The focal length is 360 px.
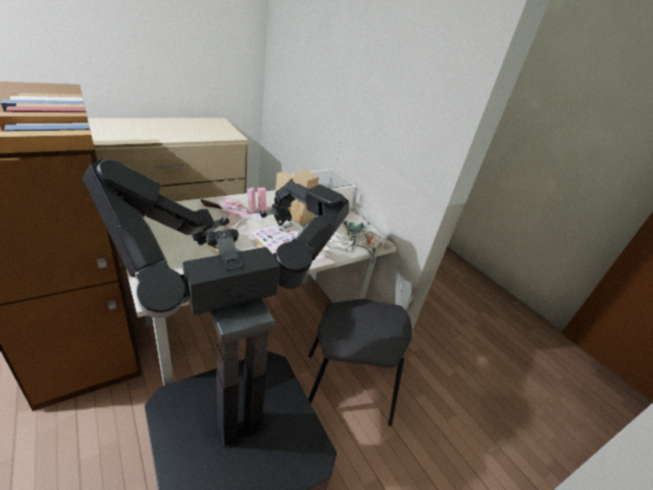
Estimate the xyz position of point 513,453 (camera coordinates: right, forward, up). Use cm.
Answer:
(90.5, 172.7, -100.8)

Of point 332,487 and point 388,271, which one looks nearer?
point 332,487

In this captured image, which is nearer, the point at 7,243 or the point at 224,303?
the point at 224,303

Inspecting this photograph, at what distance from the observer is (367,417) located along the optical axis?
1.767 metres

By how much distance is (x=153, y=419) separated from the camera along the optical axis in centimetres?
136.4

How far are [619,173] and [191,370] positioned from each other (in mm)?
2642

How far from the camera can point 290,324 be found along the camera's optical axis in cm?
219.2

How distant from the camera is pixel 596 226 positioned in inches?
88.13

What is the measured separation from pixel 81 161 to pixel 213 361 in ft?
3.879

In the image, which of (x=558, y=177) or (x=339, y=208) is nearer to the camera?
(x=339, y=208)

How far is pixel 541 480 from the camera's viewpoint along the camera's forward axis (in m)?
1.643

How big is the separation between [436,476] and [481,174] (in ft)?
7.088

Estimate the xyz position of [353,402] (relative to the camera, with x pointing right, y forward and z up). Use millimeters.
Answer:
(138, 1820, -802)

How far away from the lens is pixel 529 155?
250.7 centimetres

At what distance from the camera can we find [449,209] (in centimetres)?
148.2

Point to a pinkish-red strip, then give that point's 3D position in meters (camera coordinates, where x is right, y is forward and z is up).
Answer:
(40,109), at (-0.925, 1.156, 0.437)

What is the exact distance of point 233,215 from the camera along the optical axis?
175.8 cm

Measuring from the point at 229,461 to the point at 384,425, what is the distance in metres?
0.789
